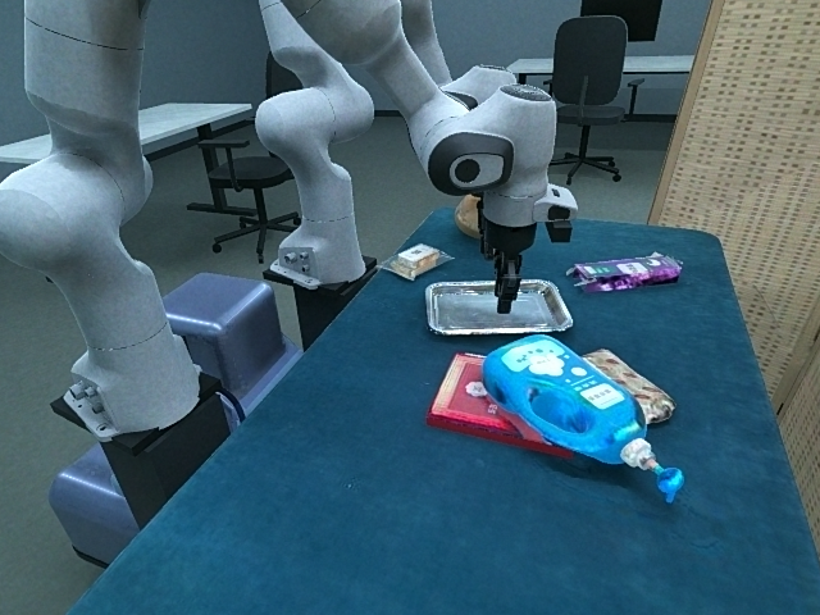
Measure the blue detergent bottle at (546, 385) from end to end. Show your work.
True size ≈ 21.2 cm
Edges: (494, 350), (630, 442)
Size in the image = √((630 - 494)² + (442 - 350)²) = 164 px
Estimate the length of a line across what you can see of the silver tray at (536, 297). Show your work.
True size ≈ 26.3 cm
Edges: (425, 309), (564, 305)
Size in the image = √((564 - 425)² + (309 - 305)²) = 139 px
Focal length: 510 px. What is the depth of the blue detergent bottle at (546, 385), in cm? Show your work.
Distance = focal length · true size / size in the image = 510 · 21.2 / 164 = 65.9 cm
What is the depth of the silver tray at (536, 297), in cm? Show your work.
Distance = focal length · true size / size in the image = 510 · 26.3 / 139 = 96.5 cm
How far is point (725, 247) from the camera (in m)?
1.40
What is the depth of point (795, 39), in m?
1.14
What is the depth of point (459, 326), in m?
0.96
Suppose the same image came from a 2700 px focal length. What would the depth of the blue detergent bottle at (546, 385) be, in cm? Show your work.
Distance = focal length · true size / size in the image = 2700 · 21.2 / 164 = 349.0 cm
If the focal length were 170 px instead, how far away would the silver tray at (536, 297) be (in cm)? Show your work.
Distance = focal length · true size / size in the image = 170 · 26.3 / 139 = 32.2 cm
